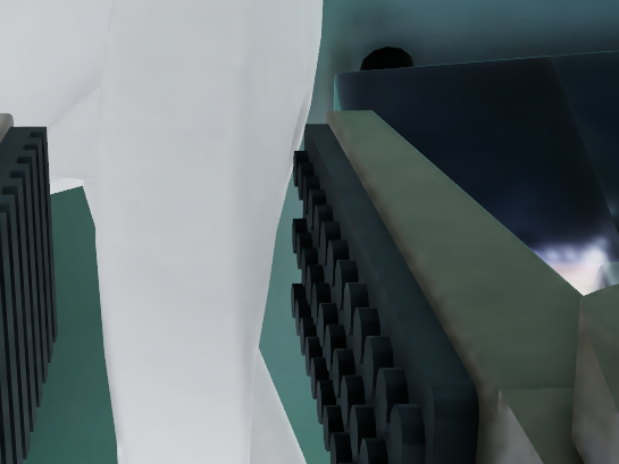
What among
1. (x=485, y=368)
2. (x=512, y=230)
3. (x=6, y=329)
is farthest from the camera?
(x=512, y=230)

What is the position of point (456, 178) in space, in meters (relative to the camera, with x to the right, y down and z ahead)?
(0.036, -0.013, 0.291)

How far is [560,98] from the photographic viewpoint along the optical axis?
1.017 ft

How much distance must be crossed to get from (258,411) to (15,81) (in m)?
0.059

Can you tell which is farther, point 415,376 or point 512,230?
point 512,230

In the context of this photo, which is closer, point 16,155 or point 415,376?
point 415,376

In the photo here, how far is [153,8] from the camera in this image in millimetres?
76

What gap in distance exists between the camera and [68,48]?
0.487ft

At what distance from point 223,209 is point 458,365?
0.025 metres

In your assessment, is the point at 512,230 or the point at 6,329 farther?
the point at 512,230

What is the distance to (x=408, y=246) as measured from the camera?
6.7 centimetres

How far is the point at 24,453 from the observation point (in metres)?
0.081

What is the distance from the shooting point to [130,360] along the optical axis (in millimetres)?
75

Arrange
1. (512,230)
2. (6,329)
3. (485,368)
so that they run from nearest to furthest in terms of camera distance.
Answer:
1. (485,368)
2. (6,329)
3. (512,230)

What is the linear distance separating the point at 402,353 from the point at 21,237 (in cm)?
3.5

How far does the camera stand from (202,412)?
0.079 m

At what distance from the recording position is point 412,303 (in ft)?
0.198

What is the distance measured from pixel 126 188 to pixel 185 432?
0.059 ft

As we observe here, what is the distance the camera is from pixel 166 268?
7.4 centimetres

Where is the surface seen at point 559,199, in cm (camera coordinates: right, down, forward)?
(6.0, -0.8, 28.6)

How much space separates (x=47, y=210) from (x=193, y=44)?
0.028m

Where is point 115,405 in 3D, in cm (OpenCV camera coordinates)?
(-1.3, 1.2, 7.8)
